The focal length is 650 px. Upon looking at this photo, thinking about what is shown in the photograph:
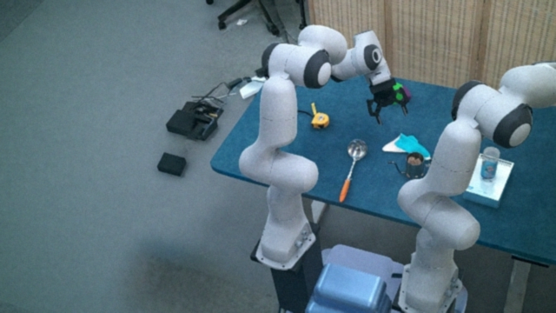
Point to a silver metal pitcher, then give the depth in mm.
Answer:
(412, 170), 2326 mm

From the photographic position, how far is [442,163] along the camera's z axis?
166.4 cm

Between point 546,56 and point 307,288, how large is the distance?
145.6 cm

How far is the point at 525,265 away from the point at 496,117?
130.4 cm

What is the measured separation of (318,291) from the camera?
2.08m

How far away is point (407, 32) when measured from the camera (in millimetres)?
3233

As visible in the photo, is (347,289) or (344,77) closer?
(347,289)

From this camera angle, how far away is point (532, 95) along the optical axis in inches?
63.71

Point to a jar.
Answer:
(490, 169)

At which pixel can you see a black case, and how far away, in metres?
[187,121], 3.800 metres

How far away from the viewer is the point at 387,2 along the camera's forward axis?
317.6 centimetres

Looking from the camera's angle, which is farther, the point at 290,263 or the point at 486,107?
the point at 290,263

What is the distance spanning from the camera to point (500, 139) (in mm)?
1589

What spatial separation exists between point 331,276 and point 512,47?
4.826 feet

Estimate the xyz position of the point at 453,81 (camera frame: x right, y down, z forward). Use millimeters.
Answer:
(877, -377, 3263)

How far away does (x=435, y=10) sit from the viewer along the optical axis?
3044 millimetres

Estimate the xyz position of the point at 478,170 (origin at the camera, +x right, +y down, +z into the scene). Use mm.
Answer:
(704, 50, 2289)

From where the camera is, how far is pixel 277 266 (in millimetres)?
2153

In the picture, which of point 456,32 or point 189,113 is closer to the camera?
point 456,32

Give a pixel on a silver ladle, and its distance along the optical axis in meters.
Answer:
(360, 150), 2.473 meters

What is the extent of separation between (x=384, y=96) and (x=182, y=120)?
176.1 cm

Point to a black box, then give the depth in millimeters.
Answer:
[171, 167], 3588 millimeters

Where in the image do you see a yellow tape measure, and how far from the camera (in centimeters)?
(320, 118), 258.9 centimeters
